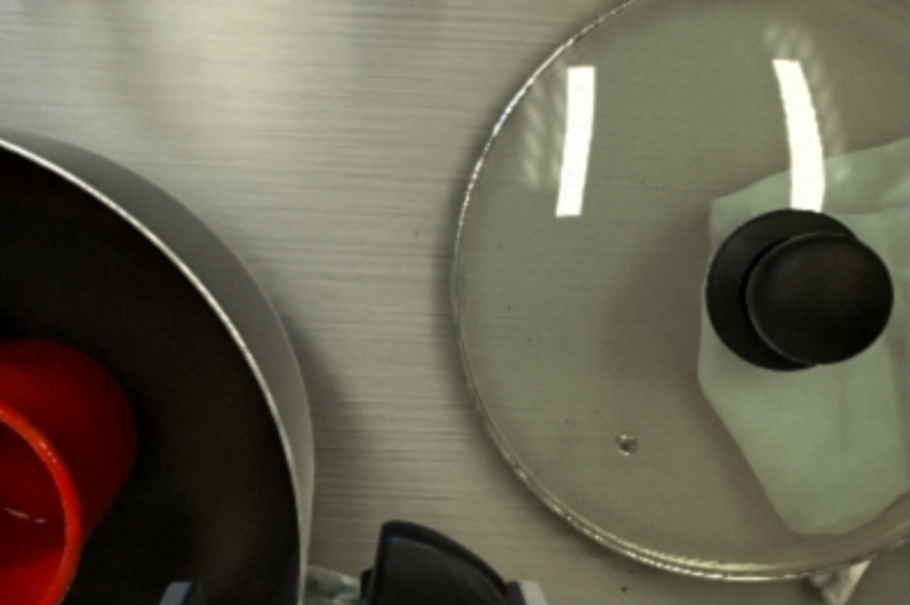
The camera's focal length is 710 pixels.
forward reach from fingertips to the glass lid at pixel 844,331 (millimetres): 69
the spot at 19,368 along-axis offset from fingertips (millimetres): 80
side offset from the fingertips to the glass lid at pixel 844,331 (millimetres; count right as positive): 158
the spot at 331,153 forward separation from the jaw tips along the approach axis (millimetres): 130
offset from gripper axis to the spot at 19,368 (millimetres; use signs: + is right and up): -120, 35
